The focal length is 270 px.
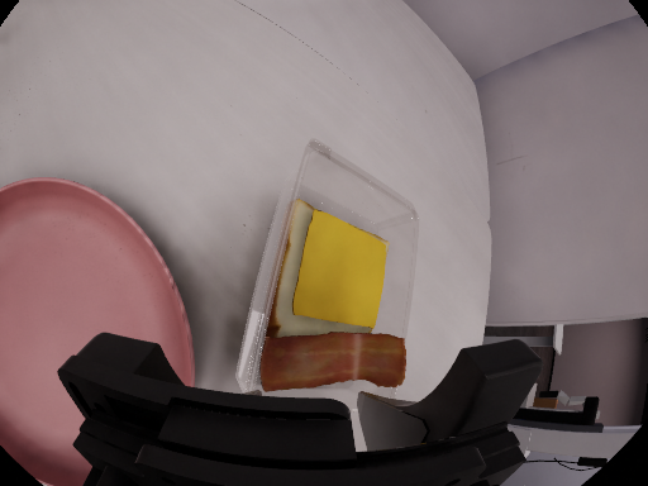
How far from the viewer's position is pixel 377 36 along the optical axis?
15.49 inches

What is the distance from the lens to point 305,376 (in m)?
0.187

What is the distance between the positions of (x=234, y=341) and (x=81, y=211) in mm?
148

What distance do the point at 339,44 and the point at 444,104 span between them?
0.975ft

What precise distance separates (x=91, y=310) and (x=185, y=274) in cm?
7.6

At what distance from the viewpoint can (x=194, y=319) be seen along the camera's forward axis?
174mm

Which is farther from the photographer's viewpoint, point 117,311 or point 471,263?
point 471,263

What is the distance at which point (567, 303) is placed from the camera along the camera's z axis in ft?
1.052

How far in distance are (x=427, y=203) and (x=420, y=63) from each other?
36.0 centimetres

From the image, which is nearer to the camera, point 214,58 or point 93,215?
point 93,215

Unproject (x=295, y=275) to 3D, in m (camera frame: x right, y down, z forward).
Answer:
(-0.021, 0.024, 0.201)

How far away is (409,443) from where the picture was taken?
66 millimetres

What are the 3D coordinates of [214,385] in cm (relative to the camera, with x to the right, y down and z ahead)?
(-8.3, 10.8, 17.2)

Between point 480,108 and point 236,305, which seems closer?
point 236,305

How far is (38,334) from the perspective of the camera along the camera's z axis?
9.8 centimetres

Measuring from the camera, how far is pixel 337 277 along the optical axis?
215mm

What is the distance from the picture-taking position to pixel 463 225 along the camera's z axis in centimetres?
42.9

